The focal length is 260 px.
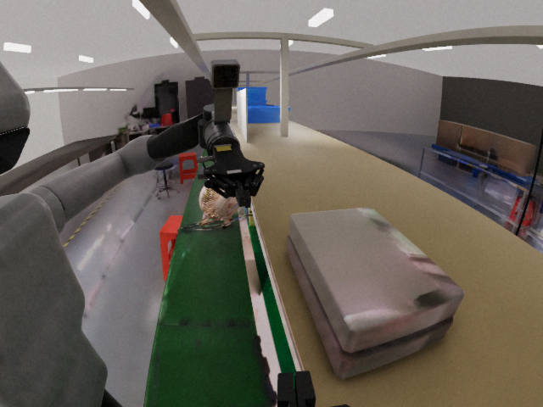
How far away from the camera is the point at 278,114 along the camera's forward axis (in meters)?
1.854

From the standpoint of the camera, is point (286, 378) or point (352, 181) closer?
point (286, 378)

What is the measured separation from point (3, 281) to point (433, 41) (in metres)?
1.180

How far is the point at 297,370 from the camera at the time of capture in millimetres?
199

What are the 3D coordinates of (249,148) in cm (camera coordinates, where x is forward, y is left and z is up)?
(97.6, 8.6, 21.0)

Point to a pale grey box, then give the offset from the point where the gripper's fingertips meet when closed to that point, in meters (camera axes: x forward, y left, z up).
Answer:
(366,272), offset (0.098, -0.073, 0.029)

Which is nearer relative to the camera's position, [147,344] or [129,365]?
[129,365]

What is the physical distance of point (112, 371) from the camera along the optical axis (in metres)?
1.107

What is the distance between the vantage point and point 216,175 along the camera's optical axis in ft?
1.157

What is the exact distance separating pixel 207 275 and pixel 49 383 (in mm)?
730

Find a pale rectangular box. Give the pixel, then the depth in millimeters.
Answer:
(409,343), 172 millimeters

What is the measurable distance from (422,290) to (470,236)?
0.286 m

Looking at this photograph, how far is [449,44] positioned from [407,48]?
0.237 m

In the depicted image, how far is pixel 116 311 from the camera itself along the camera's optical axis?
5.136ft

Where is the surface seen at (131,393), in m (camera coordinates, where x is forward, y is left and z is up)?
(1.004, 0.770, -1.044)

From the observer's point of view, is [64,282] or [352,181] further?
[352,181]

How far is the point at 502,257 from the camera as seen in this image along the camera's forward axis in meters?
0.296

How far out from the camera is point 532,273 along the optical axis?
0.809ft

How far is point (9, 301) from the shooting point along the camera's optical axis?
0.160 m
